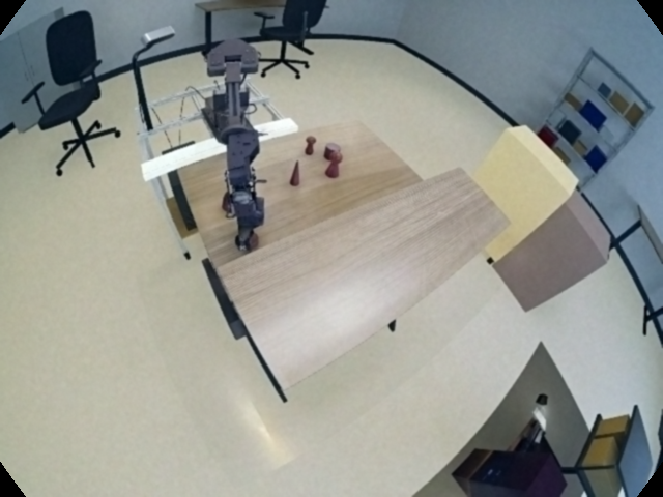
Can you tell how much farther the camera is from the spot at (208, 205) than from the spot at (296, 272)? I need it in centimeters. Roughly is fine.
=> 18 centimeters
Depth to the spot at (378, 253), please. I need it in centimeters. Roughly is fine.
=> 45 centimeters
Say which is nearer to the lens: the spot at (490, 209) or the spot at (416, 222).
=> The spot at (416, 222)
